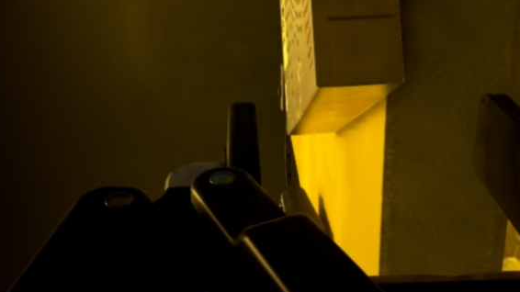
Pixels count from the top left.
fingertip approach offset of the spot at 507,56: 5.9 cm
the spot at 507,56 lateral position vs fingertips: 6.1 cm right
